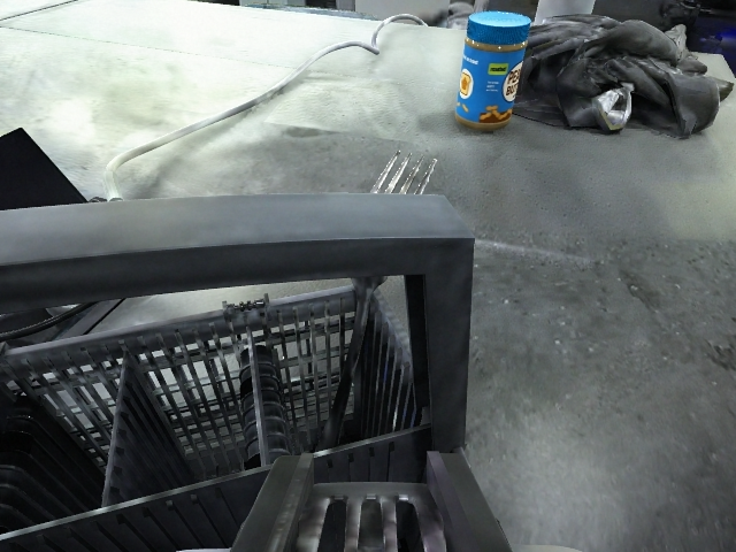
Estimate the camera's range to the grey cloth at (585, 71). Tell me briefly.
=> Close to 585 millimetres.
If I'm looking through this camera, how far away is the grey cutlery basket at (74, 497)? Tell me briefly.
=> Looks like 207 millimetres.
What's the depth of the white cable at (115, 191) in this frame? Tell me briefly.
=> Estimated at 446 millimetres.
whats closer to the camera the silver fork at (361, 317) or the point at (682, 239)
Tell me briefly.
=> The silver fork at (361, 317), it seems.
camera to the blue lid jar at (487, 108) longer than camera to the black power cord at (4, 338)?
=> Yes.
